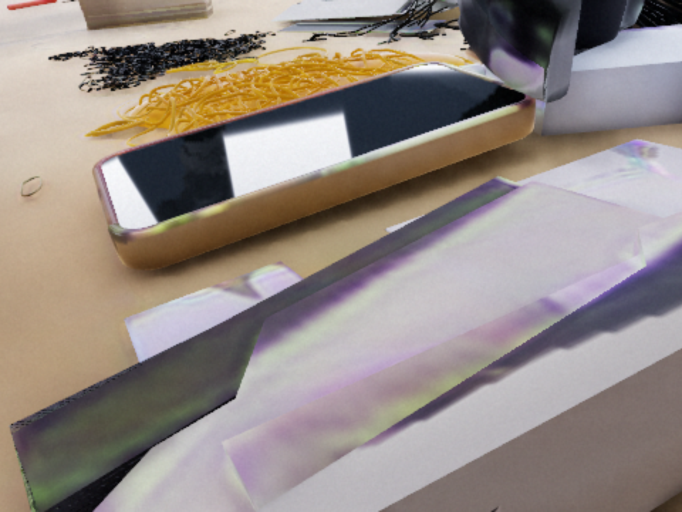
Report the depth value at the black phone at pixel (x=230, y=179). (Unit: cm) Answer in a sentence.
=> The camera is separated from the black phone at pixel (x=230, y=179) by 19.2cm.
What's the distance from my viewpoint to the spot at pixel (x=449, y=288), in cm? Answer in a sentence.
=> The distance between the lens and the spot at pixel (x=449, y=288) is 11.0cm.
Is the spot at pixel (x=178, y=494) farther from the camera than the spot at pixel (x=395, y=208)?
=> No
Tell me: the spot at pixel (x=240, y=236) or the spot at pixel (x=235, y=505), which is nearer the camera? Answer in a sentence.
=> Between the spot at pixel (x=235, y=505) and the spot at pixel (x=240, y=236), the nearer to the camera turns out to be the spot at pixel (x=235, y=505).
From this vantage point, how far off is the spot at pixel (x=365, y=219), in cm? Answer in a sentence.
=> From the lens, the spot at pixel (x=365, y=219) is about 19.5cm away.
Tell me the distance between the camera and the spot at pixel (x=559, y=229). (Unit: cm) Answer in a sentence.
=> From the lens, the spot at pixel (x=559, y=229) is about 12.3cm away.
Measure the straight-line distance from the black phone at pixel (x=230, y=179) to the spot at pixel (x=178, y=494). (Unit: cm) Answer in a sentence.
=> From the black phone at pixel (x=230, y=179) to the spot at pixel (x=178, y=494) it is 13.0cm.
